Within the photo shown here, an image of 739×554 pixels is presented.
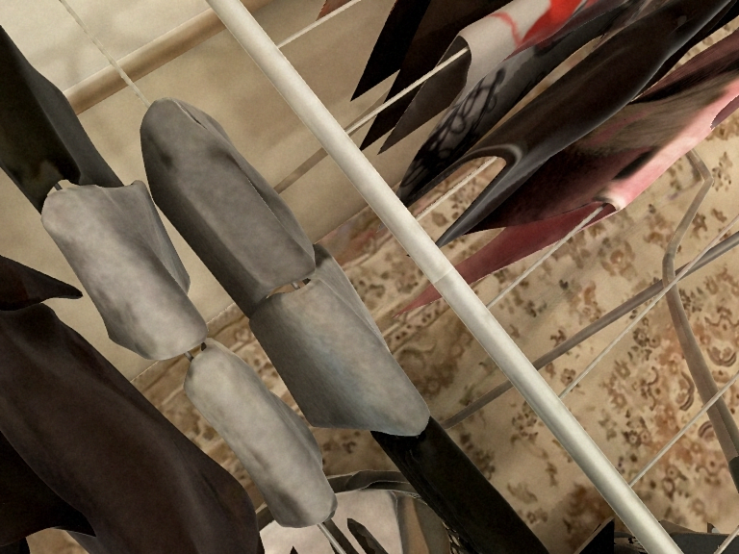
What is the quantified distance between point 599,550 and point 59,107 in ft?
3.167

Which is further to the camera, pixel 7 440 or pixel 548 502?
pixel 548 502

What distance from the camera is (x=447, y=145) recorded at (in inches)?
17.31

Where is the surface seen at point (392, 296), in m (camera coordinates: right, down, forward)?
(0.041, 0.036, 1.059)

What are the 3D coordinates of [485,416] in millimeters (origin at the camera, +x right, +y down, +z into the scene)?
(212, 257, 1063)

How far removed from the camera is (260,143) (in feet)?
3.466

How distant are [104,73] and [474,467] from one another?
0.936 meters

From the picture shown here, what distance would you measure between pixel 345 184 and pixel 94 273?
0.844 m

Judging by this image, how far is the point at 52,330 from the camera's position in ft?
0.910

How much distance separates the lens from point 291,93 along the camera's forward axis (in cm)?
30.5

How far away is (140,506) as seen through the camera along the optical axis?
0.229 m

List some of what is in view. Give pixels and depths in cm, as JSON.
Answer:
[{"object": "grey sock", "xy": [263, 228], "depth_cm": 27.3}, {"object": "metal drying rack", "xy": [627, 505], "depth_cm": 29.9}, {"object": "black sock", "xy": [466, 490], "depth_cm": 26.8}, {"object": "black garment", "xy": [644, 44], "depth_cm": 37.0}]

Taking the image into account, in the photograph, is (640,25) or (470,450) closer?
(640,25)

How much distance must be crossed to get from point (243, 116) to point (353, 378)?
2.887ft

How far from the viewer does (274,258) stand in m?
0.272

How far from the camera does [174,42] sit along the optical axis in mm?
1005

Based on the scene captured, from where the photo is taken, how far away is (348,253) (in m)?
1.054

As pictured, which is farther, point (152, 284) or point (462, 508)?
point (462, 508)
